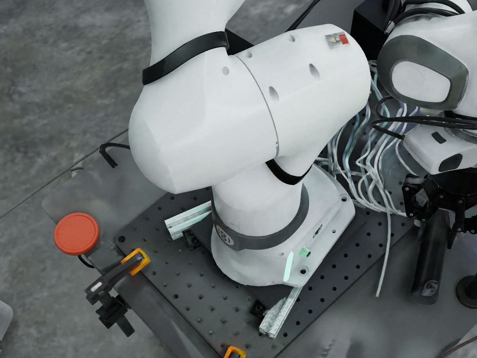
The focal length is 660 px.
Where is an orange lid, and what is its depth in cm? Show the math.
Location: (78, 239)
Edges: (55, 243), (97, 223)
Apparent size = √((97 - 55)² + (243 - 223)²) = 47 px
Real size ≈ 6.9 cm
Distance = focal length × real size / apparent size = 660 × 6.9 / 47 = 96.9 cm
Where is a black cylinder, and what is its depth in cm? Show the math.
Location: (422, 295)
Edges: (418, 254), (444, 259)
Apparent size = √((444 - 418)² + (259 - 254)²) = 26 px
Real size ≈ 3.9 cm
Distance = focal length × real size / apparent size = 660 × 3.9 / 26 = 99.0 cm
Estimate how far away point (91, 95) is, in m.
2.162
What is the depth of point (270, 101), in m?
0.621
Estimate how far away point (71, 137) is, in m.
2.098
